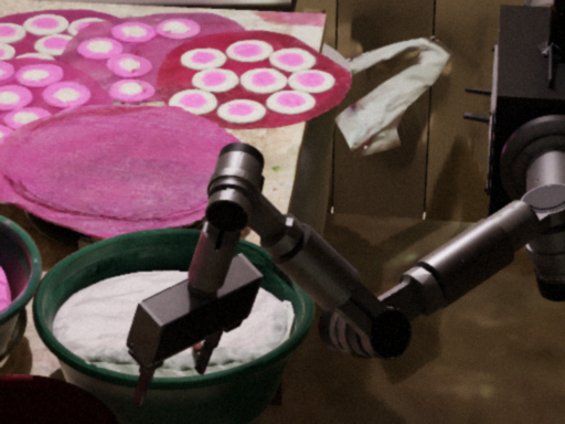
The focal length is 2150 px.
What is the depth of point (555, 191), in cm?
274.1
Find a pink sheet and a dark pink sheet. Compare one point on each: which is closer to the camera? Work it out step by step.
Pink sheet: pixel (91, 165), depth: about 339.2 cm
Dark pink sheet: pixel (242, 91), depth: about 376.5 cm
Comparison: 339.2 < 376.5
Closer to the camera: pink sheet
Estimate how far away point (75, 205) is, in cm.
328.4
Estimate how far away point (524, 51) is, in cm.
303.6
